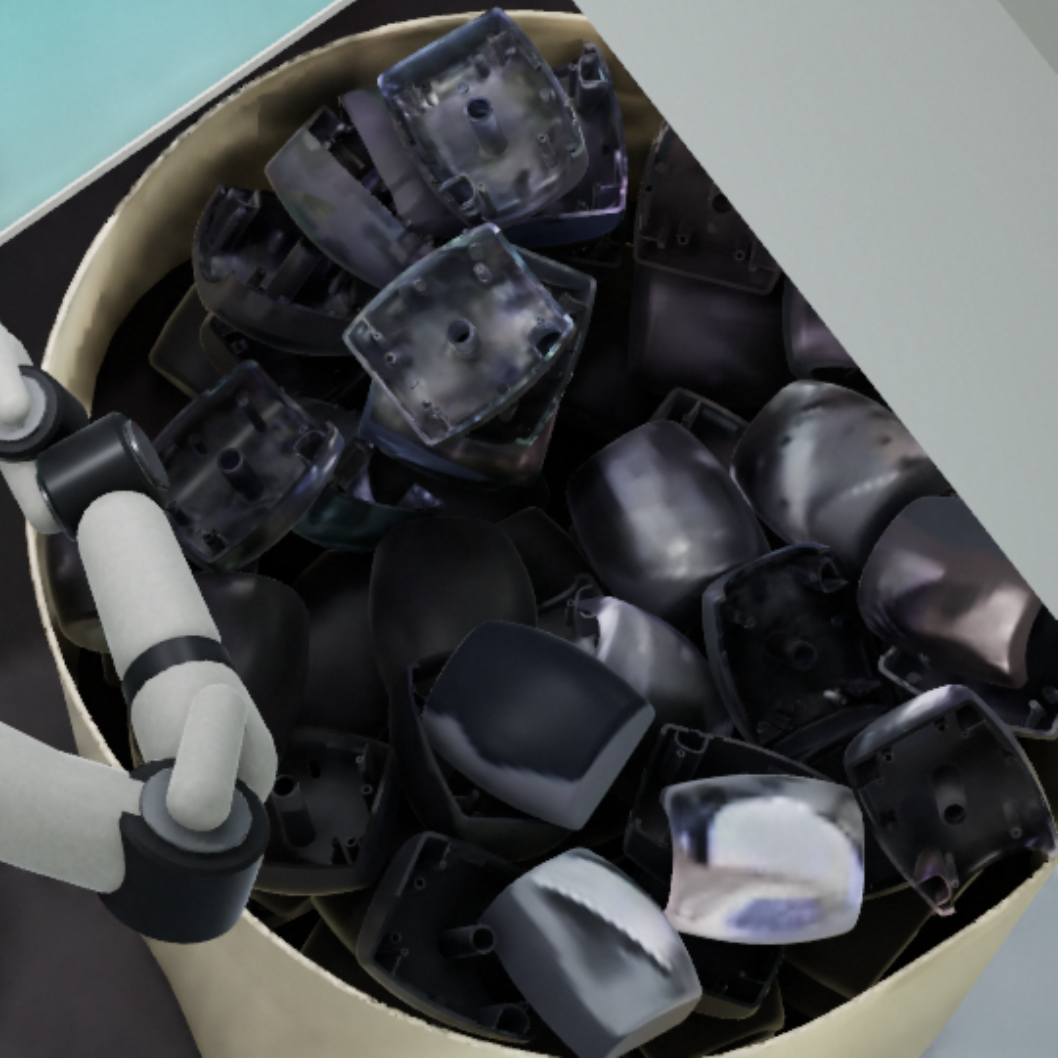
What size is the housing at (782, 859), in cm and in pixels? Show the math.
Actual span ~ 12.2 cm
Opposite edges: (673, 859), (864, 859)
Apparent span = 864 - 673 = 191 px
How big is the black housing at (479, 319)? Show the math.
Actual span ~ 12.1 cm
Opposite edges: (386, 394), (535, 275)
Apparent span = sqrt((535 - 386)**2 + (394 - 275)**2) = 191 px
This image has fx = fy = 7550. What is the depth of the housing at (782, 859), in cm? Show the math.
Depth = focal length * actual span / apparent span = 7550 * 12.2 / 191 = 482.3 cm
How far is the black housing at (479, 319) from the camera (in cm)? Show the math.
Depth = focal length * actual span / apparent span = 7550 * 12.1 / 191 = 478.3 cm
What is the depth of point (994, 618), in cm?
472.6
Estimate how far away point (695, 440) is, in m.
4.874
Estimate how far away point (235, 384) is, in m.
4.854
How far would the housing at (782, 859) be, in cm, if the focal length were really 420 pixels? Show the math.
Depth = focal length * actual span / apparent span = 420 * 12.2 / 191 = 26.8 cm
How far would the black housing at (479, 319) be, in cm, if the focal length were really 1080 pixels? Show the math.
Depth = focal length * actual span / apparent span = 1080 * 12.1 / 191 = 68.4 cm
